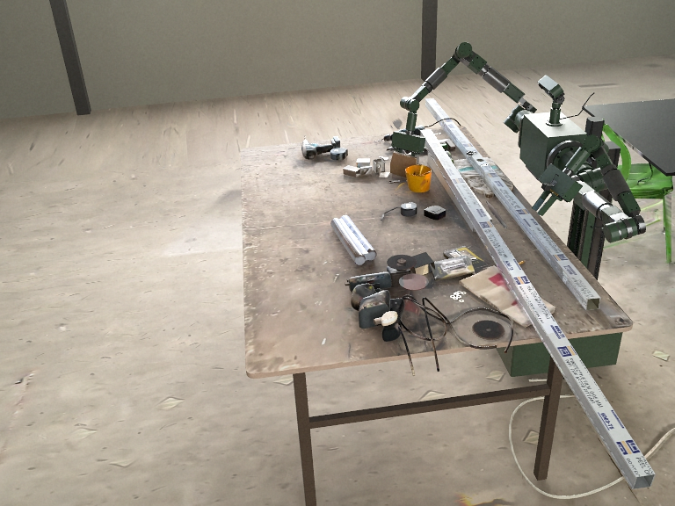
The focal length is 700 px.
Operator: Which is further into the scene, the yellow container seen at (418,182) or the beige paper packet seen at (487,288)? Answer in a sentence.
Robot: In terms of distance to the camera, between the yellow container seen at (418,182) and the beige paper packet seen at (487,288) the larger belongs to the yellow container.
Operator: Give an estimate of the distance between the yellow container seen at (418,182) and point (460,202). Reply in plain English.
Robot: Straight-line distance, the yellow container seen at (418,182) to point (460,202): 0.28 m.
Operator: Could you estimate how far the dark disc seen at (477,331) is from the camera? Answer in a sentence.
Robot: Along the camera's viewing axis, the dark disc seen at (477,331) is 2.21 m out.
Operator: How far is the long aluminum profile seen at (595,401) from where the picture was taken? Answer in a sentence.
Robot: The camera sees the long aluminum profile seen at (595,401) at a depth of 1.88 m.
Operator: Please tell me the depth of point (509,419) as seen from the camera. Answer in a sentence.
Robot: The z-distance from the camera to point (509,419) is 3.04 m.
